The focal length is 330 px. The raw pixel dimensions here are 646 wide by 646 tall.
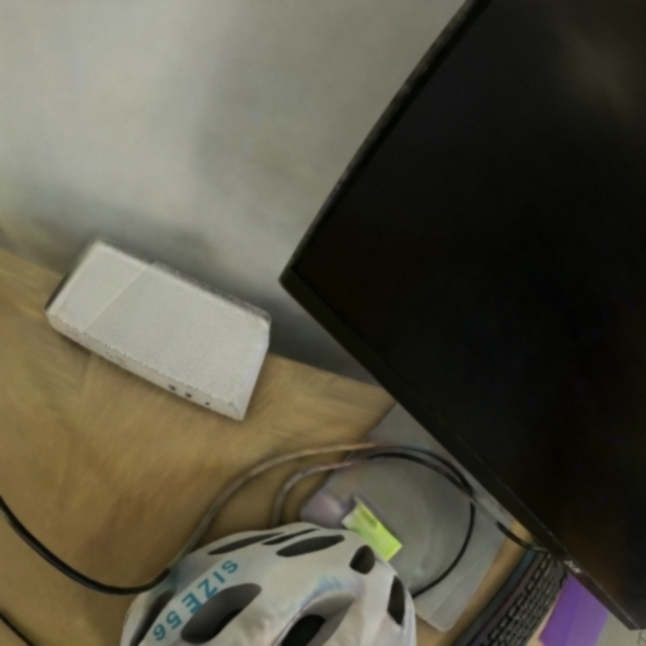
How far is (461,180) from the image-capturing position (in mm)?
78

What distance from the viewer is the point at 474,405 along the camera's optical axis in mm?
119

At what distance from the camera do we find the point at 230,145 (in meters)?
0.203

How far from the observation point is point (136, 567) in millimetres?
183

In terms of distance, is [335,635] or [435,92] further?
[335,635]

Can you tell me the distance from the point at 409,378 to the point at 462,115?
9.9cm

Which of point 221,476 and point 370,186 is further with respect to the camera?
point 221,476

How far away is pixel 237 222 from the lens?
0.269 meters

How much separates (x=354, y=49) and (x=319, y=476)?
1.057 ft

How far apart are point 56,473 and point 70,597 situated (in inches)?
4.27

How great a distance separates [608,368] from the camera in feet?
0.250

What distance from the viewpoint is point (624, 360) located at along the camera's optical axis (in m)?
0.071

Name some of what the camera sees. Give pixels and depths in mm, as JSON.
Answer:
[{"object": "black cable", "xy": [11, 520], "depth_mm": 73}, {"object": "white box", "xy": [194, 356], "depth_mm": 223}]

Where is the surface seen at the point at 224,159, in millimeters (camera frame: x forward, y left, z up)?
(214, 72, 119)

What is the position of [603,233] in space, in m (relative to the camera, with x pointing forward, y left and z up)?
(0.061, -0.071, 0.023)

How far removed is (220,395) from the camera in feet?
0.721

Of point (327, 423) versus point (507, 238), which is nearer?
point (507, 238)

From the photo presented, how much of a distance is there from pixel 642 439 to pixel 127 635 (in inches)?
11.47
